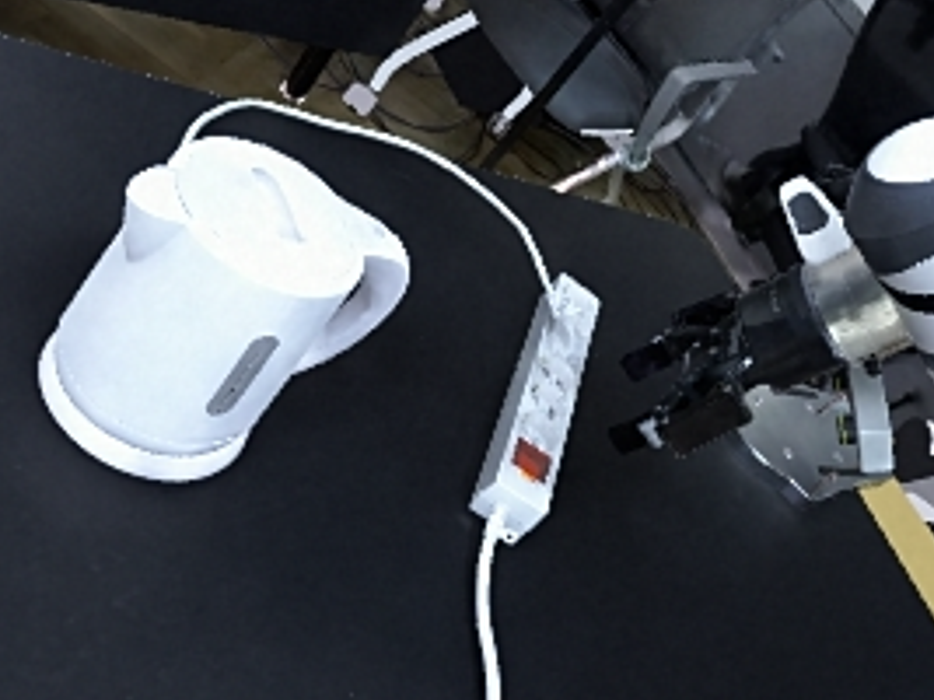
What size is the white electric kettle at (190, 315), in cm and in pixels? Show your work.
Actual span ≈ 19.8 cm
Edges: (87, 420), (324, 182)
Span in the image = √((324 − 87)² + (420 − 182)²) = 336 px
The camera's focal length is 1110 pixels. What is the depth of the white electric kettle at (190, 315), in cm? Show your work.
Distance from the camera = focal length × actual span / span in the image = 1110 × 19.8 / 336 = 65.4 cm
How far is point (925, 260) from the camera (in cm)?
58.1
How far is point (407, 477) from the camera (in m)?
0.830
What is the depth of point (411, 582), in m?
0.766
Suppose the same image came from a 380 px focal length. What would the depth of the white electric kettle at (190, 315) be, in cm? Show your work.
Distance from the camera = focal length × actual span / span in the image = 380 × 19.8 / 336 = 22.4 cm
